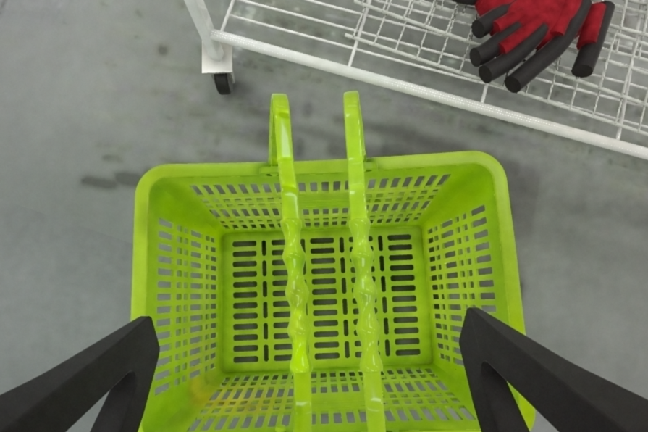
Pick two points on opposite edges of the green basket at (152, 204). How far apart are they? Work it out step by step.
Physical size ≈ 34.5 cm
Opposite edges: (132, 277), (519, 277)
Size in the image = 519 − 132 = 387 px
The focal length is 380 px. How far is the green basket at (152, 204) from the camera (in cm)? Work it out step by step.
Distance from the camera = focal length × physical size / size in the image = 380 × 34.5 / 387 = 33.9 cm
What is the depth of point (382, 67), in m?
0.578
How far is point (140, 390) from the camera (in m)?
0.102
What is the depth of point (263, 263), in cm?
53.0
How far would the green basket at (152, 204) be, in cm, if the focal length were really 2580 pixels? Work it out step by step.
Distance from the camera = focal length × physical size / size in the image = 2580 × 34.5 / 387 = 230.0 cm
